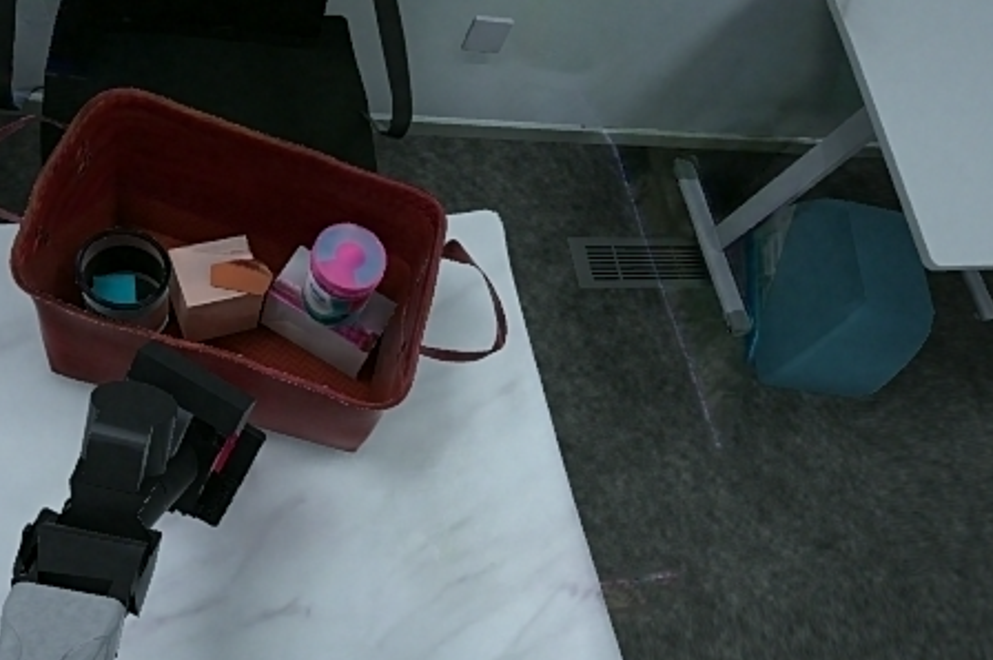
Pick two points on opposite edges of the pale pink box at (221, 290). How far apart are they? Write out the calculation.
True size ≈ 10.8 cm
Edges: (210, 241), (232, 334)
Size in the image = √((232 − 210)² + (334 − 241)²) = 96 px
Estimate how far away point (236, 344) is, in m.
0.862
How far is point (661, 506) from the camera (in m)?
1.798
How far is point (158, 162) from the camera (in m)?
0.805
